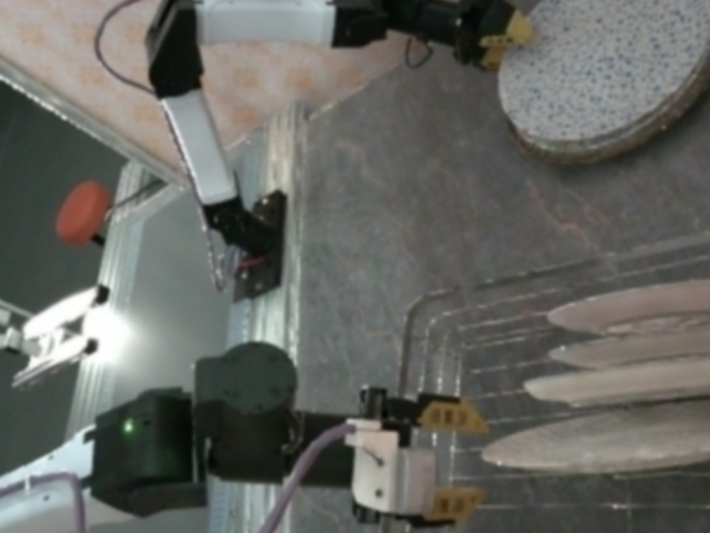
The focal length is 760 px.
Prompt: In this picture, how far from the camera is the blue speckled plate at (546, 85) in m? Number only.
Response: 0.962

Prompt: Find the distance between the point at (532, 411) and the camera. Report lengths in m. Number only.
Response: 0.814

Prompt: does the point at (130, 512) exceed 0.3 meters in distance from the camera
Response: yes

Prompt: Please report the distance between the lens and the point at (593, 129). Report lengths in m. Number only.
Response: 0.886

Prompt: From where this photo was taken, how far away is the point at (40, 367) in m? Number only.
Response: 1.617

